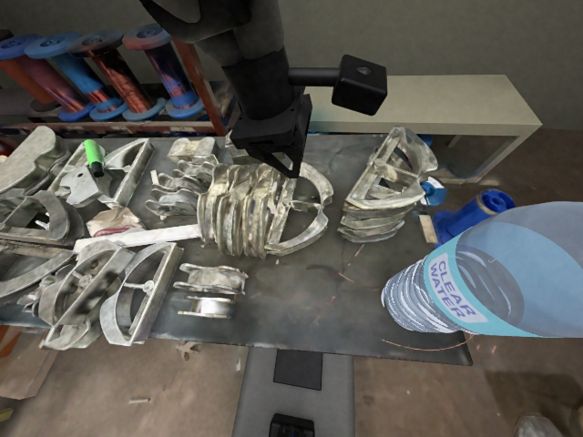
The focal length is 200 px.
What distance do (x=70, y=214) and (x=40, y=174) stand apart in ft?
0.529

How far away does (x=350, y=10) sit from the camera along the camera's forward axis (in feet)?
4.262

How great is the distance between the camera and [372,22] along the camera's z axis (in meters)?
1.327

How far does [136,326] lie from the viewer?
26.8 cm

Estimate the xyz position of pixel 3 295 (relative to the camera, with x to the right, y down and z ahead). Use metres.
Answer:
(-0.449, 0.120, 0.306)

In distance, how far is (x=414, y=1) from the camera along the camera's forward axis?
1.211m

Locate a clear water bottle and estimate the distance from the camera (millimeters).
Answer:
(520,295), 106 millimeters

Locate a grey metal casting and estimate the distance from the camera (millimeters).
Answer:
[323,184], 365 millimeters

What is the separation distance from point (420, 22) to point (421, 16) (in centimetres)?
2.7

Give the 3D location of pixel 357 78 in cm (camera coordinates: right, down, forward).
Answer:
(5.3, -11.1, 15.6)

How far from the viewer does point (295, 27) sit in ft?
4.688

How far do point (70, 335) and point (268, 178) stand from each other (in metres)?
0.350

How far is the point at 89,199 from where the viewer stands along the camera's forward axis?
37.9 centimetres

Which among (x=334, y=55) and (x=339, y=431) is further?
(x=334, y=55)

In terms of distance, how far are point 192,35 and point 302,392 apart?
1064 mm

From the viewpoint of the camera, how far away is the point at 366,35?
1391 millimetres

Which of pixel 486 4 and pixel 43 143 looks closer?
pixel 43 143

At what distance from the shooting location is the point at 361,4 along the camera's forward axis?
1.265 meters
